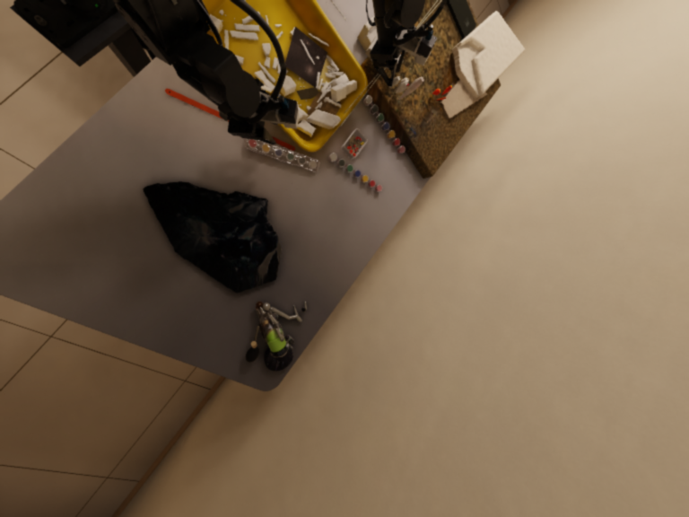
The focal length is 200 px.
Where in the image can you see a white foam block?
[498, 54]

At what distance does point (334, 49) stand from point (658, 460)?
3.175 feet

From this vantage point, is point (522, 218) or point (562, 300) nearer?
point (562, 300)

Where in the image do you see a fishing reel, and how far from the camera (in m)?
[275, 355], 0.614 m

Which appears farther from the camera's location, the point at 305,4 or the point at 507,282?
the point at 305,4

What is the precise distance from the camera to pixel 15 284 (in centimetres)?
42.2

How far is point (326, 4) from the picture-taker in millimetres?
573

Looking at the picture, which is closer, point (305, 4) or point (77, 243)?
point (77, 243)

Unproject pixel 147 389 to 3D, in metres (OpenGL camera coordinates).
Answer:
(-1.174, -0.778, -1.217)

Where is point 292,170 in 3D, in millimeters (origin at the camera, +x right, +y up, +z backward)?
(-156, 262, -605)

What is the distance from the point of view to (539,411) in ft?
1.038

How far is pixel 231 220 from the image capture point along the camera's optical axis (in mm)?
542

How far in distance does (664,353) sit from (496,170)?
0.623 m

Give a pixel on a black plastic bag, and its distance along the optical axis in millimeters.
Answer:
(235, 219), 545 millimeters

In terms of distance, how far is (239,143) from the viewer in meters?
0.542

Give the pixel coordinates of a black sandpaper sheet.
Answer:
[294,65]

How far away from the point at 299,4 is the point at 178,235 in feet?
2.187

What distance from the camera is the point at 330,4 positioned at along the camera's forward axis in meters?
0.577

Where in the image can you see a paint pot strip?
(390, 134)

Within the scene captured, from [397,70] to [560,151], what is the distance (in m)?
0.514

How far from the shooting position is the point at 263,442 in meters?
0.711

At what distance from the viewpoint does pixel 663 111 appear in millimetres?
448
